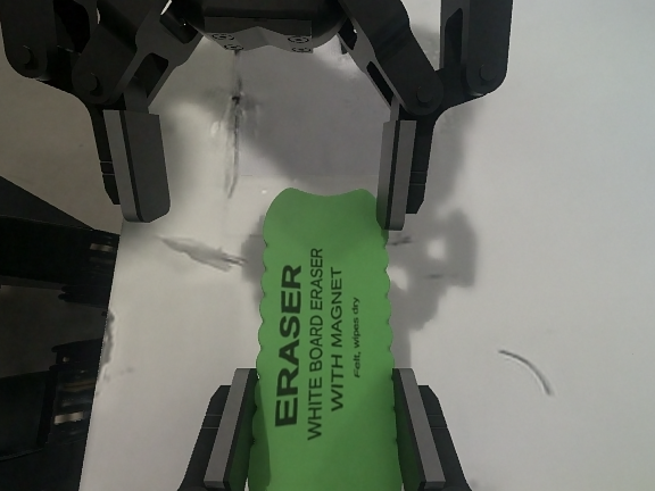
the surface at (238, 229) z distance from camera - 227 mm
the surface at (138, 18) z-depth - 85 mm
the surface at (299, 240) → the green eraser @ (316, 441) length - 74 mm
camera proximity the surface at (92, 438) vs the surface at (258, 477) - The surface at (258, 477)
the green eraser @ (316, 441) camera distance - 109 mm
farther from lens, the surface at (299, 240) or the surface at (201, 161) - The surface at (201, 161)
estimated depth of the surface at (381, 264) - 129 mm
